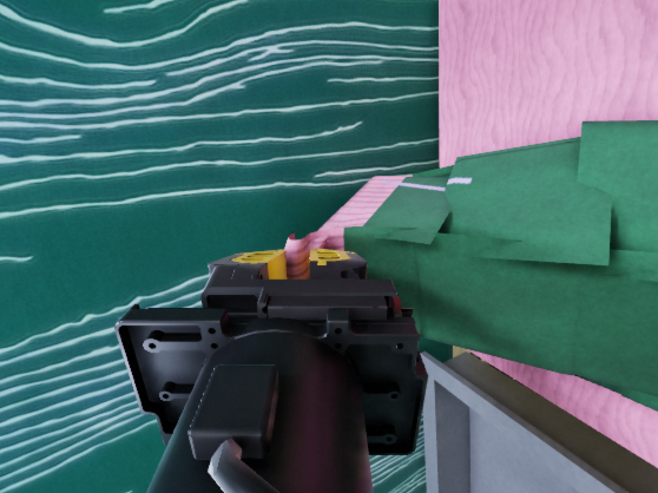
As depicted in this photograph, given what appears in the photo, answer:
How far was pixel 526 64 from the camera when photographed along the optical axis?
200mm

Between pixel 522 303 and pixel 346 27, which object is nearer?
pixel 522 303

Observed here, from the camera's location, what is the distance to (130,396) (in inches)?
10.00

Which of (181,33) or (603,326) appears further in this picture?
(181,33)

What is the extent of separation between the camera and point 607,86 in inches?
6.60

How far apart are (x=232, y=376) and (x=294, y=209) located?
0.216m

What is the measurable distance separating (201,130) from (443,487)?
51.0 cm

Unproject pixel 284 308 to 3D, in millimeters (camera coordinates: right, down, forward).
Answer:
(-15, 20, 105)

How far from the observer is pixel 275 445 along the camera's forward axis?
7.0 cm

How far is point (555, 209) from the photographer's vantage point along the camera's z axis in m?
0.161

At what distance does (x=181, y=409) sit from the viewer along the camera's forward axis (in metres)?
0.121

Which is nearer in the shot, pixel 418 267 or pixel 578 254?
pixel 578 254

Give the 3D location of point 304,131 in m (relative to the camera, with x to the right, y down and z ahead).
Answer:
(-0.023, -0.105, 0.268)

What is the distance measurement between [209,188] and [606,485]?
36.1 cm

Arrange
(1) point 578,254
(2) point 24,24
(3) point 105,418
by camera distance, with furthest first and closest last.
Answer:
(3) point 105,418, (2) point 24,24, (1) point 578,254

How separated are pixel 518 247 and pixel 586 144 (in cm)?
6.7

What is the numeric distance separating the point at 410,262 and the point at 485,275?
42 mm

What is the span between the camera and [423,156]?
33.9 centimetres

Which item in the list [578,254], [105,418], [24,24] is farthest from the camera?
[105,418]

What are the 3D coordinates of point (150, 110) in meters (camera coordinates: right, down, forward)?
(-0.129, -0.099, 0.212)

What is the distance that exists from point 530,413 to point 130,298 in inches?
14.62

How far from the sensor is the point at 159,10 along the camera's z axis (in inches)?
7.87

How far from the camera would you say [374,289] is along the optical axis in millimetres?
111
